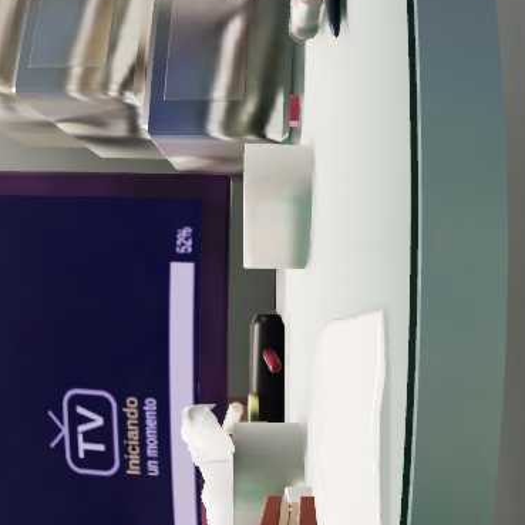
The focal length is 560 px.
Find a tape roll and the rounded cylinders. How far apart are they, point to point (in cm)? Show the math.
Tape roll: pixel (272, 182), depth ≈ 35.6 cm
Rounded cylinders: pixel (300, 23), depth ≈ 31.7 cm
Offset across the image ≈ 9.5 cm
Depth offset = 35.6 - 31.7 = 3.9 cm
Total distance = sqrt(offset across the image^2 + depth offset^2) = sqrt(9.5^2 + 3.9^2) = 10.3 cm
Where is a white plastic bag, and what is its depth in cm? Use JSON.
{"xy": [339, 352], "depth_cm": 19.1}
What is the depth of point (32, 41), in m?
0.479
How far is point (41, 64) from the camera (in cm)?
47.6
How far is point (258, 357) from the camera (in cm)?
56.8
